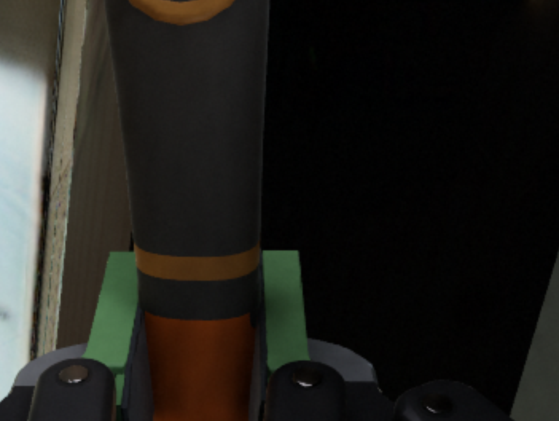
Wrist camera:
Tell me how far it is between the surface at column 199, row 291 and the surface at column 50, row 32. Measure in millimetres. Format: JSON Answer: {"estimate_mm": 532}
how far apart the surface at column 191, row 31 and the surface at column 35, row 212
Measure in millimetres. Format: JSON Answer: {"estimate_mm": 576}
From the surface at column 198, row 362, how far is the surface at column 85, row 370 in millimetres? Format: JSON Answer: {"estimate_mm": 26}
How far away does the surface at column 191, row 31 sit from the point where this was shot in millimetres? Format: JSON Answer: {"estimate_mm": 120}
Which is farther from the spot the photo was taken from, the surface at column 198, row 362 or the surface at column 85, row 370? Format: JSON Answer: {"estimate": "surface at column 198, row 362"}
